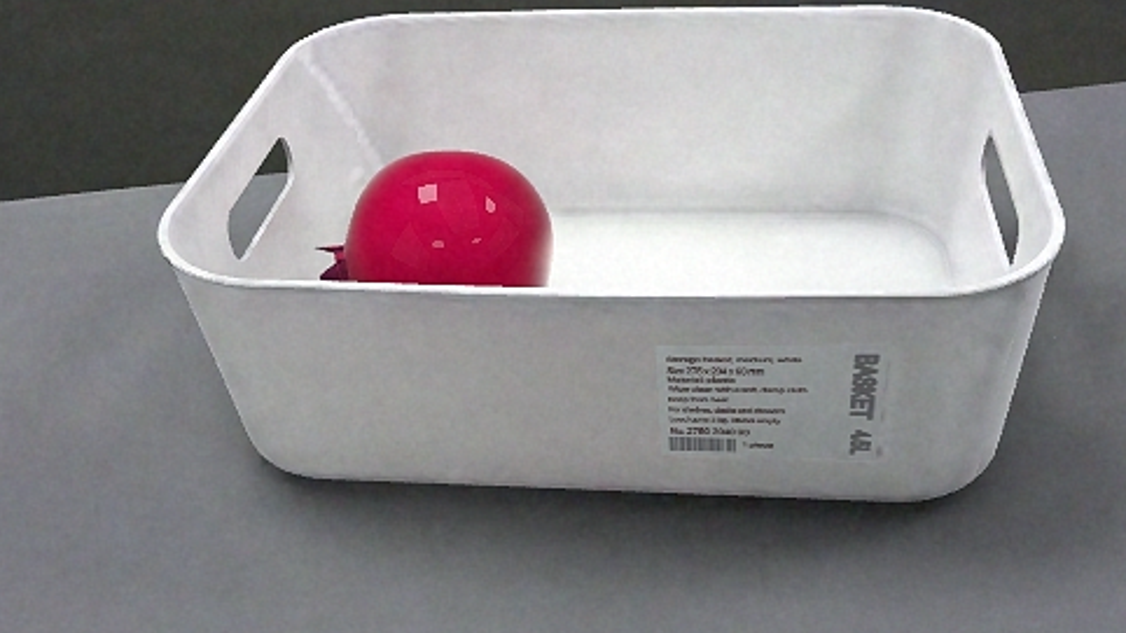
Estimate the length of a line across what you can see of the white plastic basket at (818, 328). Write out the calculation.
Physical span ≈ 28.5 cm
Edge pixels: (159, 224), (1053, 260)
Apparent span = √((1053 − 159)² + (260 − 224)²) = 895 px
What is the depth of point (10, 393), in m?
0.482
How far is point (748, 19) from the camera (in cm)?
50.7
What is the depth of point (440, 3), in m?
0.775
